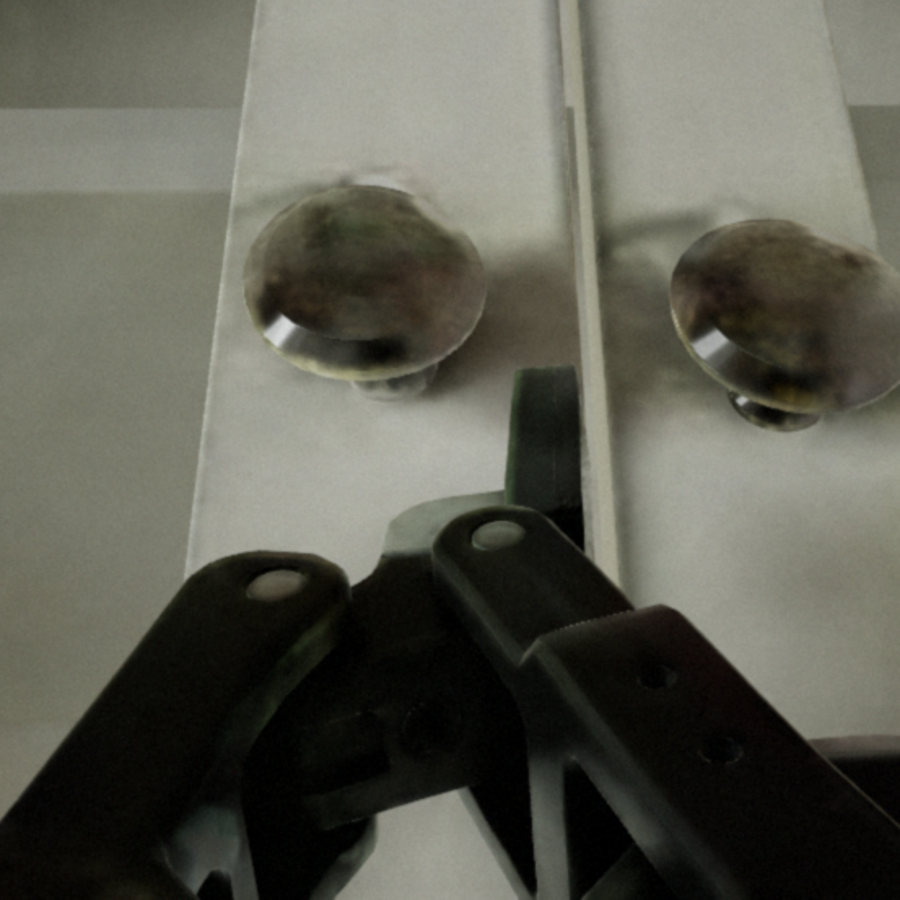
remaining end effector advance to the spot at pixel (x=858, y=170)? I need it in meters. 0.086 meters
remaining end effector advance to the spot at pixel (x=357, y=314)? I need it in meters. 0.019 meters
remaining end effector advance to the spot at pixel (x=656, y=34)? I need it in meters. 0.117 meters
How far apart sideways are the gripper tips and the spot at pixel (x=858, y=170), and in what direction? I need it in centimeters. 2.4 centimeters to the right
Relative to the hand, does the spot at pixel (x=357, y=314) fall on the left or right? Left
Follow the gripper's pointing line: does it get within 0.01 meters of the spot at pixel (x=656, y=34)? No
